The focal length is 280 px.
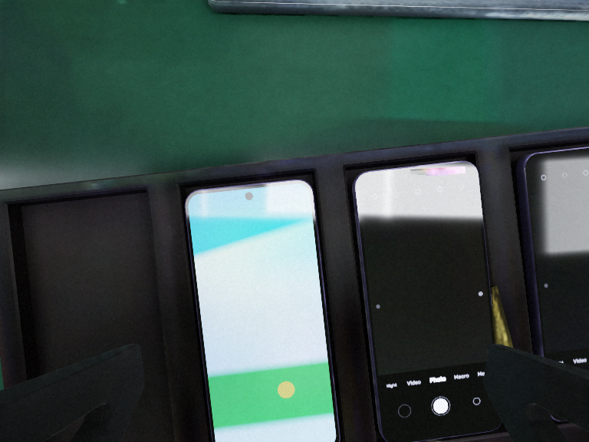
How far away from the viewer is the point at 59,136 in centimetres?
18.3

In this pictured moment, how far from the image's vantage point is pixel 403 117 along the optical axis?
0.190 m

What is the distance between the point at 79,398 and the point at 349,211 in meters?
0.142

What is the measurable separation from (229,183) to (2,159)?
149 mm

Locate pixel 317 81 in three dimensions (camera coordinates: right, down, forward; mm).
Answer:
(15, -92, 188)

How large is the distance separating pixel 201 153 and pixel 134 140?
4.4 centimetres

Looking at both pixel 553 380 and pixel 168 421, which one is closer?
pixel 553 380

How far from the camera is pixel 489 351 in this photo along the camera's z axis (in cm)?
8.0

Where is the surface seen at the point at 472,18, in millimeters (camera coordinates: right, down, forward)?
(120, -137, 192)

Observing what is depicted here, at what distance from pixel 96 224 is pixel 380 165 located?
178 mm

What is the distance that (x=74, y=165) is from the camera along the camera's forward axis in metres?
0.184

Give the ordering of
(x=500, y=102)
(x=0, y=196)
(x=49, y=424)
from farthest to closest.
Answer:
(x=500, y=102) → (x=0, y=196) → (x=49, y=424)

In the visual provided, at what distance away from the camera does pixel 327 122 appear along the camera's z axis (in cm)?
18.9

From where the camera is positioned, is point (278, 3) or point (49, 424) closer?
point (49, 424)

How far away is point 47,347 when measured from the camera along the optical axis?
17.2 cm

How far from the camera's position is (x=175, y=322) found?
0.544 feet

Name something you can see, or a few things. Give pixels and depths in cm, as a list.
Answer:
- small yellow strip [498, 326]: 16.9 cm
- black phone [432, 204]: 16.7 cm

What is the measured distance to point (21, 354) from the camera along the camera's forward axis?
6.43 inches
